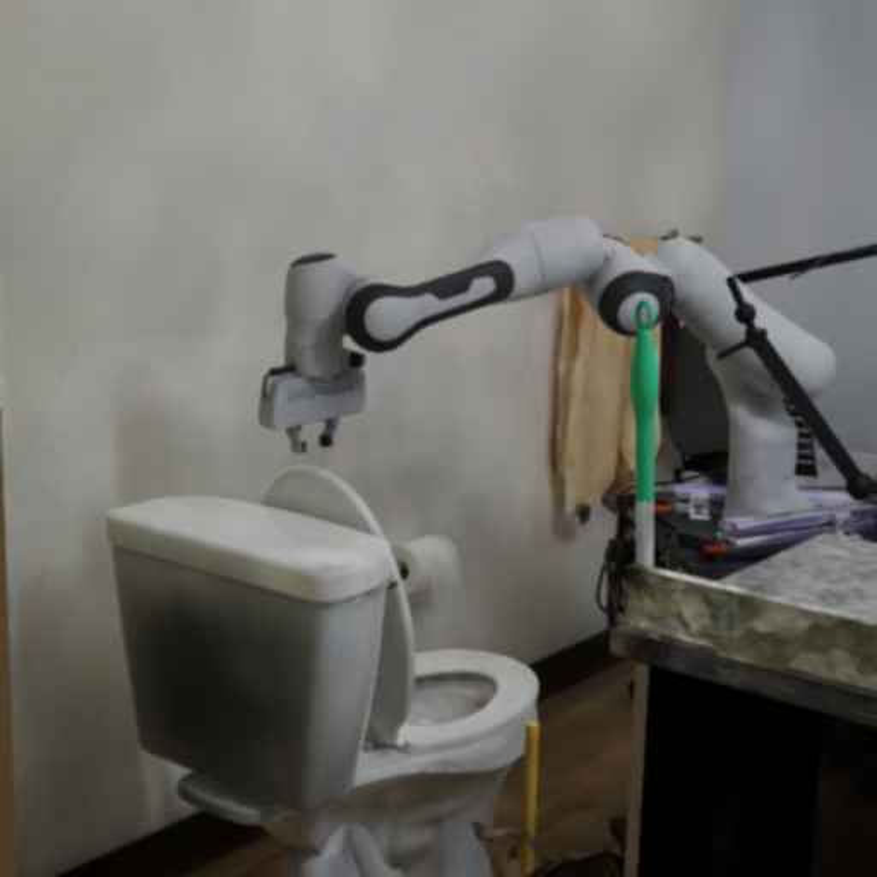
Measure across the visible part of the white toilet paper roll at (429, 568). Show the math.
Real span: about 11.8 cm
Edge pixels: (419, 537), (437, 590)
Span in pixels = sqrt((437 - 419)^2 + (590 - 537)^2) = 56 px
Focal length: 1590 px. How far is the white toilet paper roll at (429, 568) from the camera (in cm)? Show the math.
Distance from the camera = focal length * real span / span in pixels = 1590 * 11.8 / 56 = 335.0 cm
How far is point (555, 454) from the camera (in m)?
3.74
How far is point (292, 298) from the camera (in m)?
2.37
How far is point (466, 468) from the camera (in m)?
3.54
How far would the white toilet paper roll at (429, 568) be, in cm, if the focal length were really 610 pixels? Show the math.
Distance from the camera = focal length * real span / span in pixels = 610 * 11.8 / 56 = 128.5 cm
